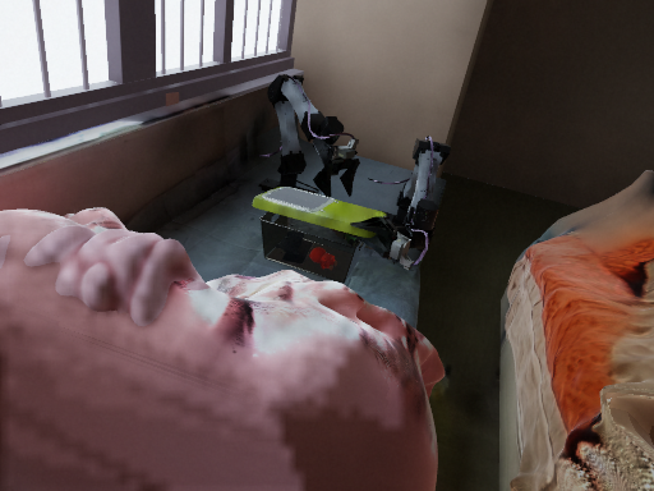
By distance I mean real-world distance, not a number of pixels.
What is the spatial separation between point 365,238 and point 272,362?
2.506 ft

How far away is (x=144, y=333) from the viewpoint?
1.754 ft

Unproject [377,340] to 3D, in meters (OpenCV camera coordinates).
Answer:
(0.069, 0.131, 0.654)

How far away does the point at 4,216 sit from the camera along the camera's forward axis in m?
0.651

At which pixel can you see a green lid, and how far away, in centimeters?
[334,216], 129.9 centimeters

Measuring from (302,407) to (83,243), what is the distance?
0.351 metres

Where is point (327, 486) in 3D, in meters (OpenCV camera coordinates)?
(0.001, 0.247, 0.487)

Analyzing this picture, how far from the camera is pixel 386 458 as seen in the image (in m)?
0.542

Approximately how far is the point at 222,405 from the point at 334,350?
0.144 meters

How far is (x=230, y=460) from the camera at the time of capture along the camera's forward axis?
49.1 centimetres

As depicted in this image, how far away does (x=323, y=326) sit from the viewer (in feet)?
1.952

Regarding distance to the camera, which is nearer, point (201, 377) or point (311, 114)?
point (201, 377)

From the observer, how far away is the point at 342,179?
160.9 centimetres

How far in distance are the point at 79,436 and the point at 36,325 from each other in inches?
5.39

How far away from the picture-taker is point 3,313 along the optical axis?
1.843 feet

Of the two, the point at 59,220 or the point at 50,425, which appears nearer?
the point at 50,425

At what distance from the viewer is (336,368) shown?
0.553 metres

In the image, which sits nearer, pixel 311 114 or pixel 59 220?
pixel 59 220
